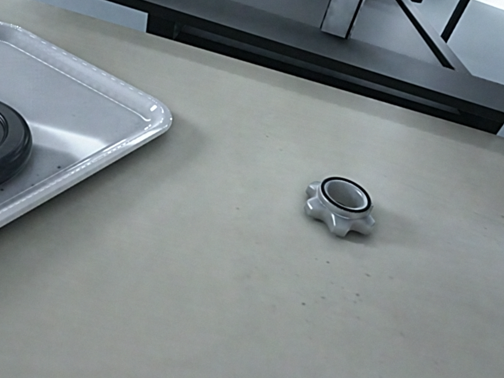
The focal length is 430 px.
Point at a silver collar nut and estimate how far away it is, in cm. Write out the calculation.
Location: (328, 209)
Edges: (304, 209), (372, 203)
Size in the image = √((372 − 304)² + (209 − 203)²) = 68 px
True size ≈ 4.7 cm
Distance from the camera = focal length × true size ÷ size in the image = 430 × 4.7 ÷ 68 = 29.7 cm
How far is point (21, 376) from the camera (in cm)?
16.6
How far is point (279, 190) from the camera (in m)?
0.30
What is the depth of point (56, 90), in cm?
31.5
